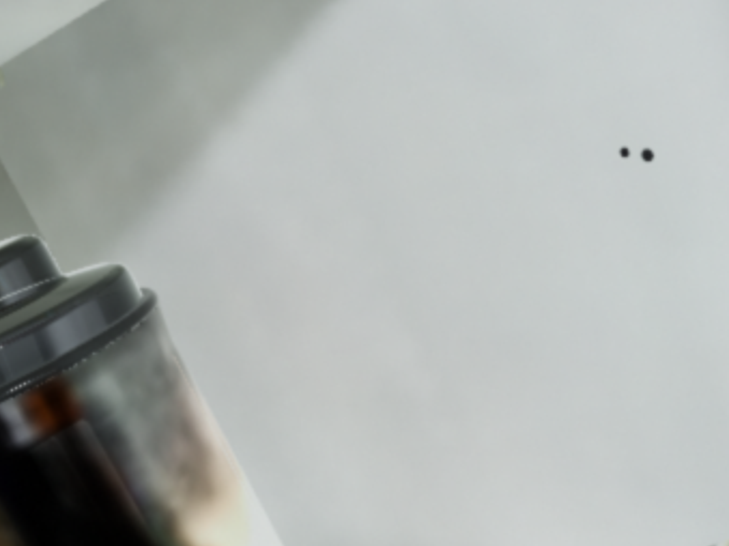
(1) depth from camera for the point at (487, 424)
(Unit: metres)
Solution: 0.226 m.
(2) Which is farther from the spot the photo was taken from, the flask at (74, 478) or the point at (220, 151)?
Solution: The point at (220, 151).
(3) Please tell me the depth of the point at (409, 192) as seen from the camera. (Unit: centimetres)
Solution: 21.0 cm.
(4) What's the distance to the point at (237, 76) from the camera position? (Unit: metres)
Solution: 0.231 m.
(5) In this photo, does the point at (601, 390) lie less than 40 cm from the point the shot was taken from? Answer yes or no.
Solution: Yes.
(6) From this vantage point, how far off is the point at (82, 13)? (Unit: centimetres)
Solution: 26.0 cm.
